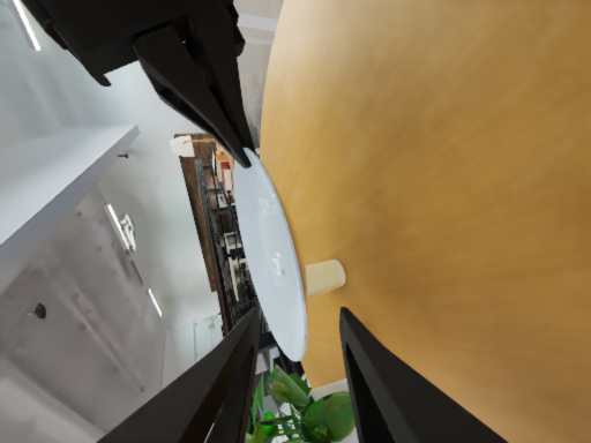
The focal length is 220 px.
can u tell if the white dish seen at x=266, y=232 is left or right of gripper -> left
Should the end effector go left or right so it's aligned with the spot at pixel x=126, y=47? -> left
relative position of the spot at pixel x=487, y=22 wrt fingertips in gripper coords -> 13 cm right, 15 cm up, 10 cm forward
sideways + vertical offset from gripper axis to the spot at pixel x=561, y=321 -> 17 cm right, 3 cm down
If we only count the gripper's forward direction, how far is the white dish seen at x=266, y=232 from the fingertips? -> 9 cm
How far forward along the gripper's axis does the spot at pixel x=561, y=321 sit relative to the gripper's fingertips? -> 3 cm
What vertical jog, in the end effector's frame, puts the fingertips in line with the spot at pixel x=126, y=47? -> 12 cm up
